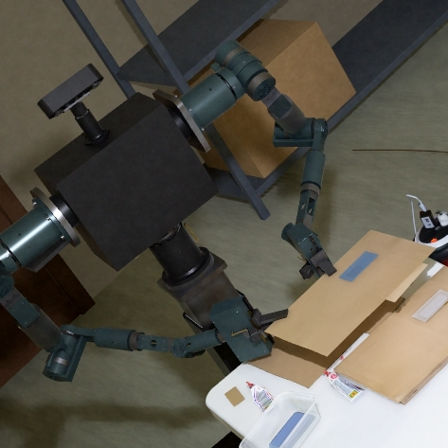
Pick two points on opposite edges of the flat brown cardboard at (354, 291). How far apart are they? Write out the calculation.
Real span ≈ 35.9 cm
Edges: (299, 345), (409, 240)
Apparent span = √((409 − 299)² + (345 − 240)²) = 152 px
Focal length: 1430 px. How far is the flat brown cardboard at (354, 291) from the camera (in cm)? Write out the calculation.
Distance from the camera = focal length × real span / apparent span = 1430 × 35.9 / 152 = 337.7 cm
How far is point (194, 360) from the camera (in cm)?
502.7
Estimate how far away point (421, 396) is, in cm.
299.7
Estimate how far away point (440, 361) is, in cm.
303.7
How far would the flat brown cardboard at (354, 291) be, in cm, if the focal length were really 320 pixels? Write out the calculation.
Distance from the camera = focal length × real span / apparent span = 320 × 35.9 / 152 = 75.6 cm
